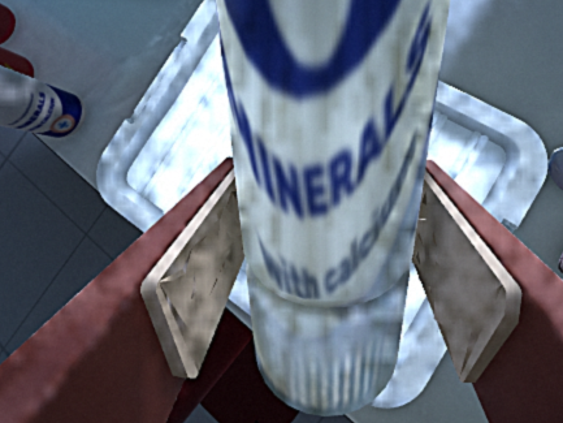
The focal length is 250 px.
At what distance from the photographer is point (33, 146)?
4.552 feet

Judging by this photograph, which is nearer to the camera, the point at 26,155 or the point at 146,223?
the point at 146,223

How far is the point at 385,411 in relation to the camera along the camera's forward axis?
19.4cm

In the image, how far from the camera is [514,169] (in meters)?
0.138

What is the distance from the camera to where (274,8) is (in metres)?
0.028

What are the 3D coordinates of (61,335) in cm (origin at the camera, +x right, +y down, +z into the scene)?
(-2.1, 1.1, 3.2)

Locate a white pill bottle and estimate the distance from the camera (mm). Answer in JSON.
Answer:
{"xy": [314, 0], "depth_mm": 26}

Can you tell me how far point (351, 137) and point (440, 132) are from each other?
7.00 inches

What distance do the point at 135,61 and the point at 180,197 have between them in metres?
0.150

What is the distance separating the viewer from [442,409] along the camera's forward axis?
0.593 feet

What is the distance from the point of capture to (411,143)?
3.5 centimetres

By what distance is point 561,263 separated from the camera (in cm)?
13.6

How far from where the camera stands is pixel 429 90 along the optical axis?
0.108ft

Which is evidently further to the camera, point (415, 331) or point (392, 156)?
point (415, 331)

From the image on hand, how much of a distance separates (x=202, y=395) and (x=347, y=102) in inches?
23.83

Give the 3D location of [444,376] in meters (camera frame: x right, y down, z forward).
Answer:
(0.121, 0.115, 0.179)

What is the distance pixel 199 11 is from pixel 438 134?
232 millimetres

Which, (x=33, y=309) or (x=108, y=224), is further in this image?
(x=33, y=309)
